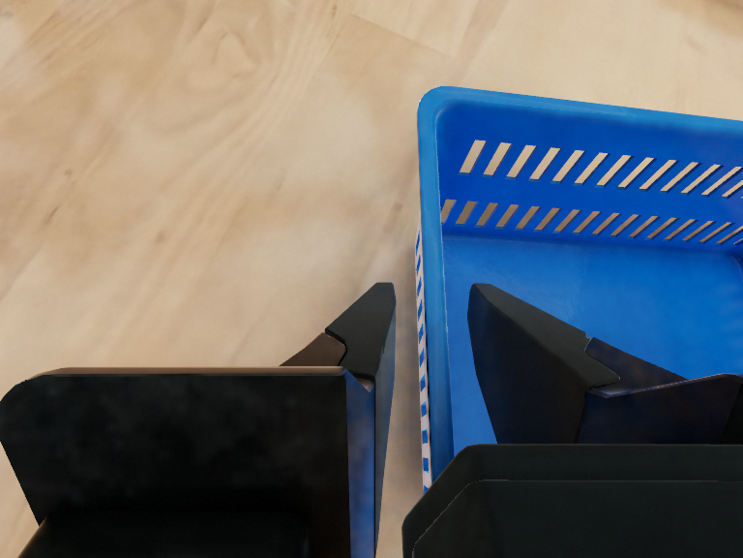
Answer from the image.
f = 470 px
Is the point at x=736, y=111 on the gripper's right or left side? right
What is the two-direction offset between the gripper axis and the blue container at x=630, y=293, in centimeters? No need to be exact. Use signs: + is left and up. [-8, -2]
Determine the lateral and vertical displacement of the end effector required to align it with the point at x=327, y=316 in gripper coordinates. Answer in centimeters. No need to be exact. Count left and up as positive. [3, -2]
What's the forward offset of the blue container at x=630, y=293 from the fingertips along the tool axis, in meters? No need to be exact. 0.05
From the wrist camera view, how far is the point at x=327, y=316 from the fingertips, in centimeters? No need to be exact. 5
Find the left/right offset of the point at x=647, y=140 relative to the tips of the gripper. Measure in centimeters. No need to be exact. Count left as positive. -6
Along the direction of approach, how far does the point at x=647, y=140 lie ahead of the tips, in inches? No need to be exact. 1
